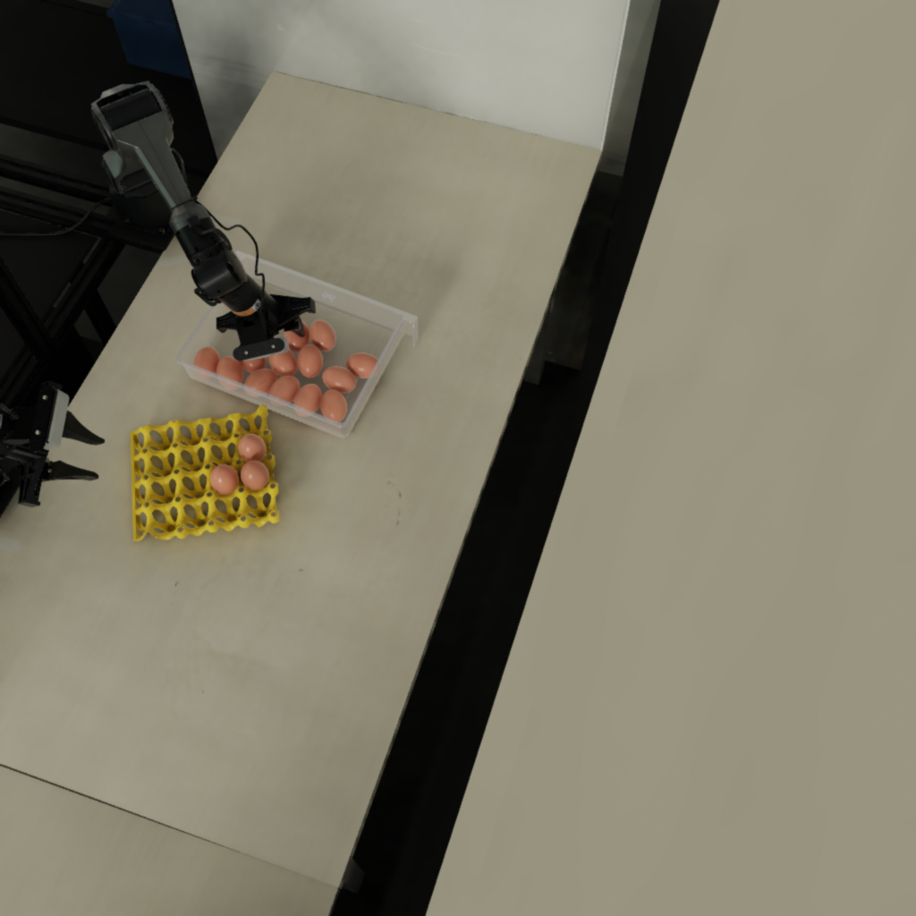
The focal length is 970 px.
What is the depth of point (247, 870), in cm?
127.5
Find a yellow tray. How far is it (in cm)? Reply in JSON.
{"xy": [223, 445], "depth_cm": 154.1}
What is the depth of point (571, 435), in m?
2.456
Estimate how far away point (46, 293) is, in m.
1.728
